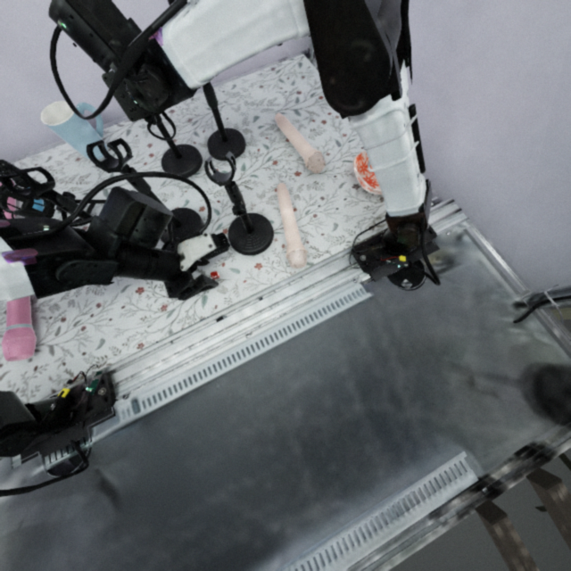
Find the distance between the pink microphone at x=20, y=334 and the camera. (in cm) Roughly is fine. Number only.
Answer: 43
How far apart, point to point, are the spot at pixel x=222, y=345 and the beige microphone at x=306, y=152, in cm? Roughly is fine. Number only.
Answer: 53
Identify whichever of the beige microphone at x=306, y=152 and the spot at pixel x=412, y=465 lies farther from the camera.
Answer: beige microphone at x=306, y=152
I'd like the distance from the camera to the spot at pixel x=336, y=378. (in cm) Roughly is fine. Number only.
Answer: 42
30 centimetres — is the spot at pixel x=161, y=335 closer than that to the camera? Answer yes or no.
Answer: No
